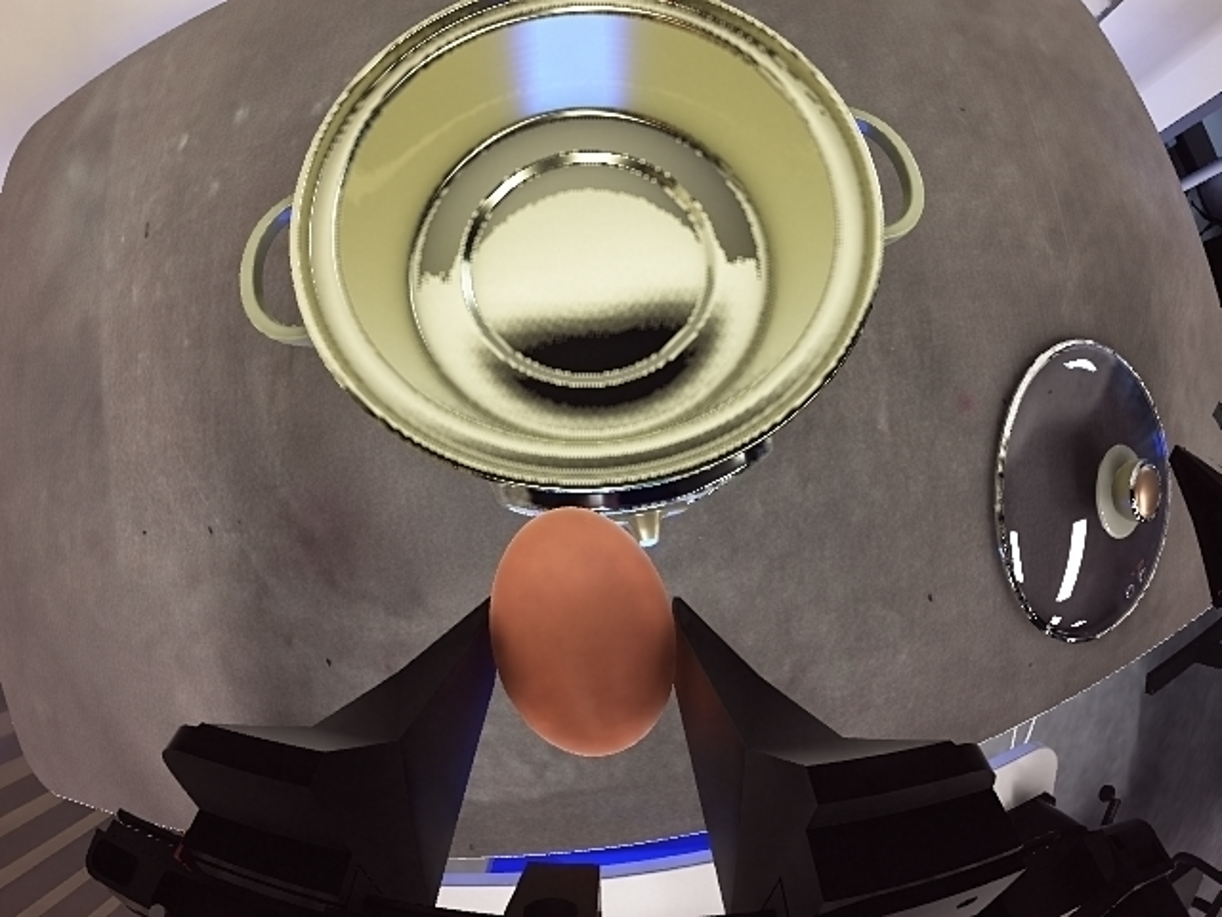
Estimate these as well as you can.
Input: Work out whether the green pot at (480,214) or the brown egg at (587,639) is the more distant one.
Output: green pot
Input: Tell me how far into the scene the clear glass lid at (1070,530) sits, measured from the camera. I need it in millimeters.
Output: 297
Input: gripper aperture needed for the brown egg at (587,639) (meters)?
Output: 0.040
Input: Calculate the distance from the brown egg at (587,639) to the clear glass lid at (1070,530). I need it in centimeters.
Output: 38.0
